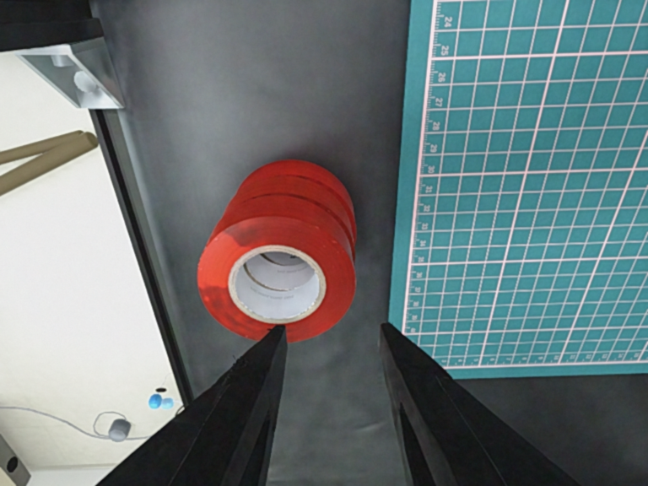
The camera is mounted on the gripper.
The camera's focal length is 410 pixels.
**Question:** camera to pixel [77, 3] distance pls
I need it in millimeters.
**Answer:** 154 mm

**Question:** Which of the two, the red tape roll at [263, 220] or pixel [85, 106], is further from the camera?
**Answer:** pixel [85, 106]

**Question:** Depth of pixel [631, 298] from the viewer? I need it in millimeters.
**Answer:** 232 mm

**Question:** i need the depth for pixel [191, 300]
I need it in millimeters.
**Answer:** 231 mm

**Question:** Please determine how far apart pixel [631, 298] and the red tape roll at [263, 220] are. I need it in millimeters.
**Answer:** 217 mm

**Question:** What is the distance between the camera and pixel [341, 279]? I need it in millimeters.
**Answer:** 156 mm

